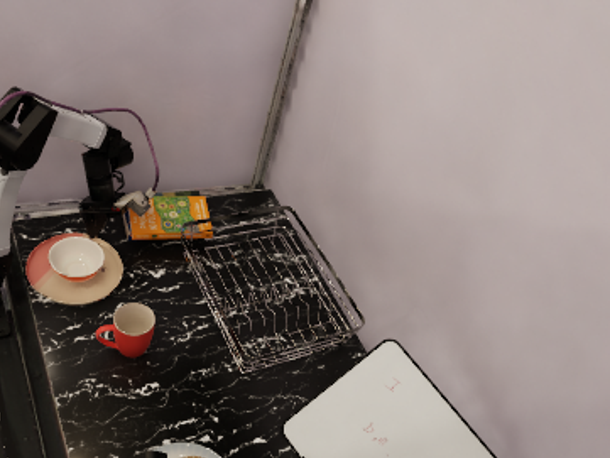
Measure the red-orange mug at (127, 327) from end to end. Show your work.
Real size: about 10.7 cm
Edge pixels: (116, 349), (140, 304)
Apparent size = sqrt((140 - 116)^2 + (349 - 304)^2) = 51 px
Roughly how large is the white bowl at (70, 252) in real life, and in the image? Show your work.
Real size: about 11.7 cm
Edge pixels: (49, 259), (104, 259)
Apparent size = 104 - 49 = 55 px
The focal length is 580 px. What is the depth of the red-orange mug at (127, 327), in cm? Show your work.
Depth = focal length * real size / apparent size = 580 * 10.7 / 51 = 121.7 cm
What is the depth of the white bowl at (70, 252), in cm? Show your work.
Depth = focal length * real size / apparent size = 580 * 11.7 / 55 = 123.4 cm
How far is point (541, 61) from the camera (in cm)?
87.5
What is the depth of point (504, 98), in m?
0.947
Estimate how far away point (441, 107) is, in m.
1.071
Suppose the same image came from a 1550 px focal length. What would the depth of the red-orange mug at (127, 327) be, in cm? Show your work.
Depth = focal length * real size / apparent size = 1550 * 10.7 / 51 = 325.2 cm
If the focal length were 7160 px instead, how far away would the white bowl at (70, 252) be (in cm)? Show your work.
Depth = focal length * real size / apparent size = 7160 * 11.7 / 55 = 1523.1 cm
